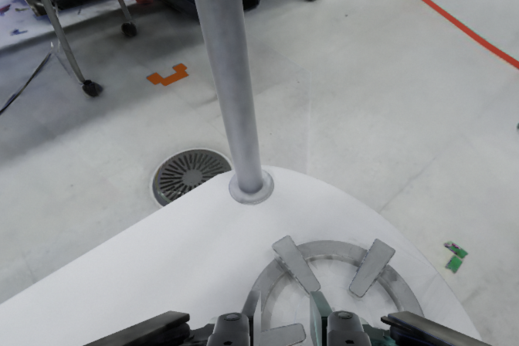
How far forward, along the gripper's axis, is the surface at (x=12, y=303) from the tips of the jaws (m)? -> 0.08 meters
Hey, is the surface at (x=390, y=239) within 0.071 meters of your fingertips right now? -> no
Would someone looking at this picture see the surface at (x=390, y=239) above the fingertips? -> yes
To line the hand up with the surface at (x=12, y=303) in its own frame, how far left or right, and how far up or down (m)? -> 0.21 meters to the left, 0.02 meters down
